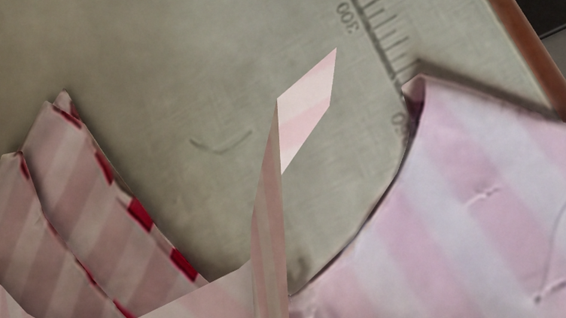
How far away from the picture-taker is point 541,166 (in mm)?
206

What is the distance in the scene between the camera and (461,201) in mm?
214

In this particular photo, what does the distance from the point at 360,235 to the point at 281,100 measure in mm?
121

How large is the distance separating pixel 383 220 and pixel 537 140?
5.5cm

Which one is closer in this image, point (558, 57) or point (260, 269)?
point (260, 269)

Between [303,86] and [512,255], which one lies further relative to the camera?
[512,255]

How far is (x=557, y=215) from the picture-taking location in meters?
0.201

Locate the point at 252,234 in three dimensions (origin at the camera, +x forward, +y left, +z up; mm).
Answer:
(158, 8, -19)

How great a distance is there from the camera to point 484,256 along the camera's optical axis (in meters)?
0.208

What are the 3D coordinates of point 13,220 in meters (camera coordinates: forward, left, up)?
(0.284, 0.122, -0.028)

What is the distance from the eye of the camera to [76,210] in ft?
0.904

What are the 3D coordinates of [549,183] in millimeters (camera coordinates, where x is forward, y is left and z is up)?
(204, -82, -8)

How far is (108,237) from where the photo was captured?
26.5cm

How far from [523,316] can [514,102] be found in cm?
6.7

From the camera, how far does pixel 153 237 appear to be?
0.256 meters

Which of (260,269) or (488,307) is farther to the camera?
(488,307)

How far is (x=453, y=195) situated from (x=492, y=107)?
0.031 meters

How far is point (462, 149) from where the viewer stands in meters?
0.216

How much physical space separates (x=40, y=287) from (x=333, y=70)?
196 millimetres

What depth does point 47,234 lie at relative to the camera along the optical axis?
272 mm

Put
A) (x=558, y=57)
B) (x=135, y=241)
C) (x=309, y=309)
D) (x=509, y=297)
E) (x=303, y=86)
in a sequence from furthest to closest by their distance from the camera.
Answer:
1. (x=558, y=57)
2. (x=135, y=241)
3. (x=309, y=309)
4. (x=509, y=297)
5. (x=303, y=86)

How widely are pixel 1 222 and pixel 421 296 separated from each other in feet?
0.623

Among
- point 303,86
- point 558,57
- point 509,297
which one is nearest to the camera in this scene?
point 303,86
